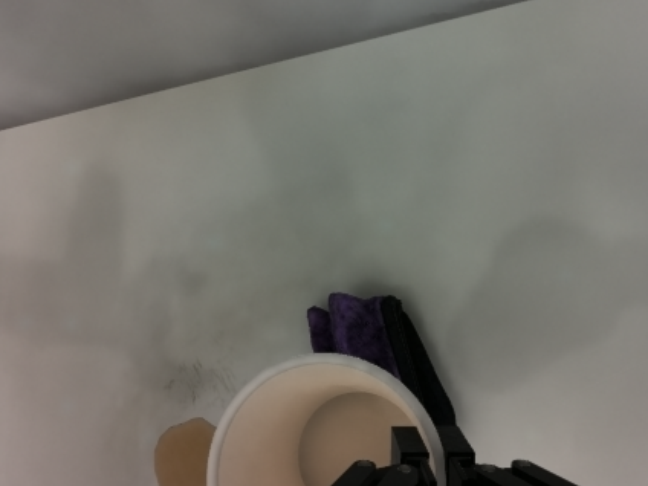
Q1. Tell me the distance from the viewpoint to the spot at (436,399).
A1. 35.6 cm

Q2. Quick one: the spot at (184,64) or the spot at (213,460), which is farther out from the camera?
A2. the spot at (184,64)

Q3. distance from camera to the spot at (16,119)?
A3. 68.2 cm

